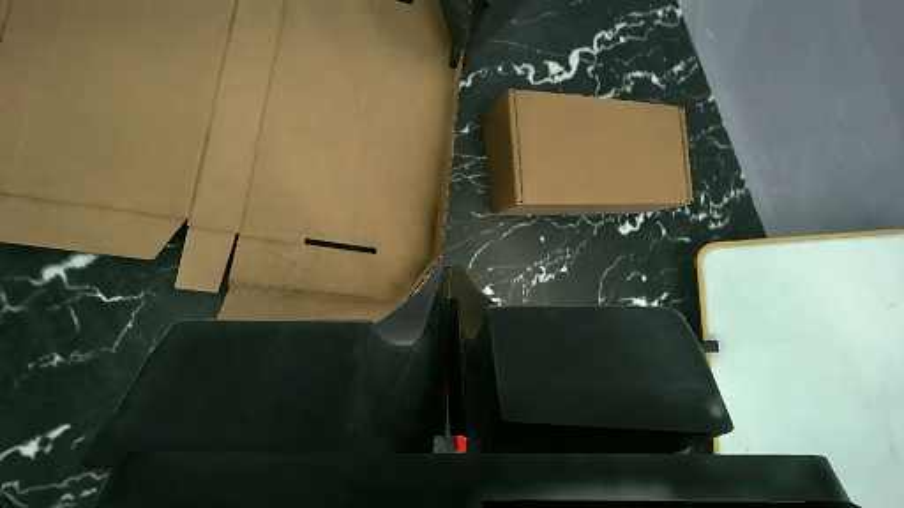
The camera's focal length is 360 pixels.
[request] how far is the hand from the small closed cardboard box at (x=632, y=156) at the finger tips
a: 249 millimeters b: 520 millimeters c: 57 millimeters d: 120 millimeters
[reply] a
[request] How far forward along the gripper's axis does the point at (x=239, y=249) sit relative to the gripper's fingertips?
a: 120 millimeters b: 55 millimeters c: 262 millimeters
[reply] b
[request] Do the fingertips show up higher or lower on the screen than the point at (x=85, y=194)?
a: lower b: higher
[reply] a
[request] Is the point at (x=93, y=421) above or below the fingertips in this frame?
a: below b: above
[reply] a
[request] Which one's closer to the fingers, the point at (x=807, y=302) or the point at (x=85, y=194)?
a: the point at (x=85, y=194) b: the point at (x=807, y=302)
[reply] a
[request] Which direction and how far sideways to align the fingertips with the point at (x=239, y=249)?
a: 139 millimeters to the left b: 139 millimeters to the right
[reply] a
